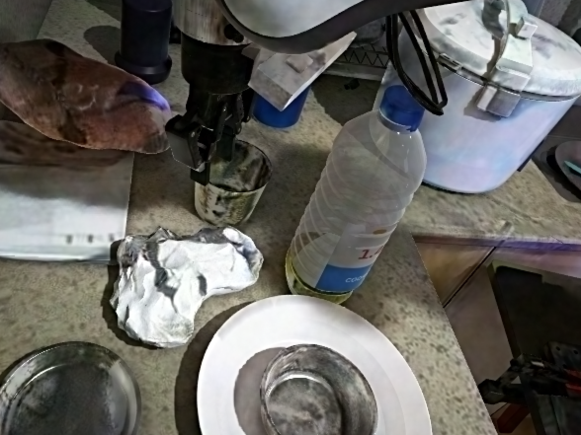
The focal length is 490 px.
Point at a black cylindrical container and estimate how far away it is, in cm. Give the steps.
Location: (152, 59)
Opposite edges: (120, 36), (169, 36)
Span in the image = 169 − 120 = 49 px
Real span ≈ 8.3 cm
Distance = focal length × real span ÷ span in the image = 490 × 8.3 ÷ 49 = 83.0 cm
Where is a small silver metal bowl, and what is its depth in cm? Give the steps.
Location: (311, 393)
Opposite edges: (259, 395), (374, 395)
Span in the image = 374 − 259 = 115 px
Real span ≈ 11.4 cm
Distance = focal length × real span ÷ span in the image = 490 × 11.4 ÷ 115 = 48.6 cm
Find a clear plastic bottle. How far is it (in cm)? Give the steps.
Location: (351, 219)
Opposite edges: (314, 192), (396, 226)
Span in the image = √((396 − 314)² + (226 − 192)²) = 89 px
Real span ≈ 9.1 cm
Distance = focal length × real span ÷ span in the image = 490 × 9.1 ÷ 89 = 50.1 cm
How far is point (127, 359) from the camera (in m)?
0.511
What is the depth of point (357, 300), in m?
0.619
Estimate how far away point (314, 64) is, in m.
0.406
